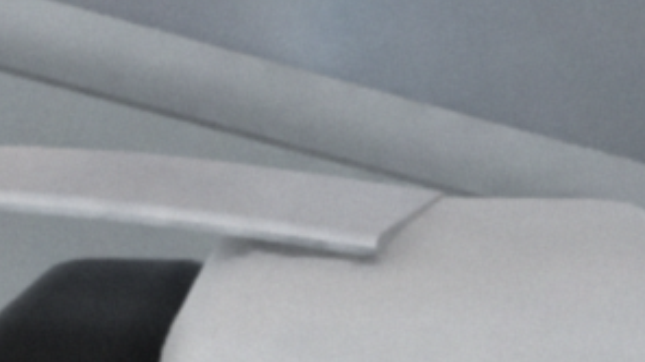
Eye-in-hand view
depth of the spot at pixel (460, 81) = 29 centimetres
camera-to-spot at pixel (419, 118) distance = 29 centimetres
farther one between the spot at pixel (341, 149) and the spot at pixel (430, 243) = The spot at pixel (341, 149)
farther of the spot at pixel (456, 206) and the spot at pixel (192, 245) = The spot at pixel (192, 245)
